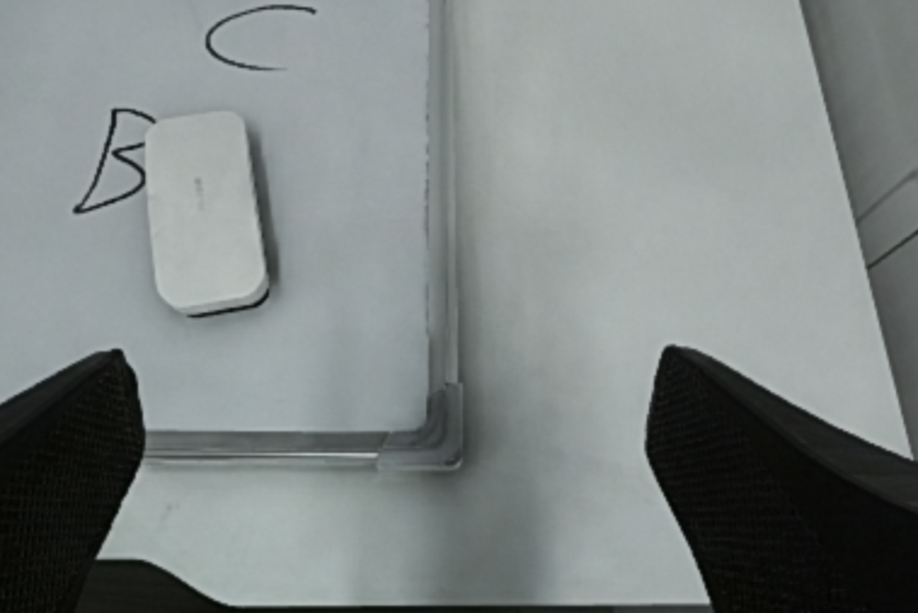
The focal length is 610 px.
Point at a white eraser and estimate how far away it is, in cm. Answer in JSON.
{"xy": [219, 253], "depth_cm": 34.3}
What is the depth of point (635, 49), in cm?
45.0
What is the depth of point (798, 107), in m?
0.44
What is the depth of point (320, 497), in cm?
34.5
